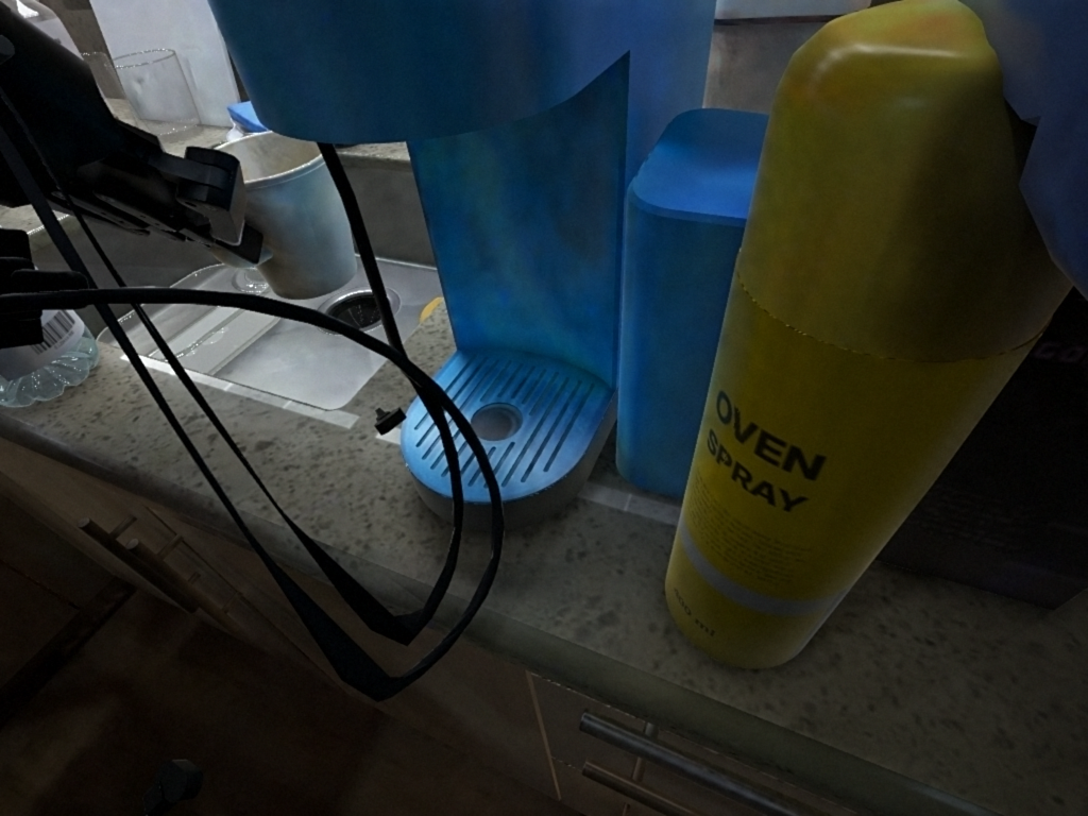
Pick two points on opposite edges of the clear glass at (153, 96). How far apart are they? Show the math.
Physical size ≈ 8.0 cm
Edges: (131, 105), (187, 84)
Size in the image = √((187 - 131)² + (105 - 84)²) = 60 px
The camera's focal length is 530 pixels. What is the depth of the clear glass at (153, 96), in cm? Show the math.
Depth = focal length · physical size / size in the image = 530 · 8.0 / 60 = 70.7 cm
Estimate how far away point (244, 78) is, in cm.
14.4
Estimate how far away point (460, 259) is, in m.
0.30
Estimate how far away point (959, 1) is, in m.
0.10
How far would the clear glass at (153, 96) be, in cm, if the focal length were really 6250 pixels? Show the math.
Depth = focal length · physical size / size in the image = 6250 · 8.0 / 60 = 833.3 cm
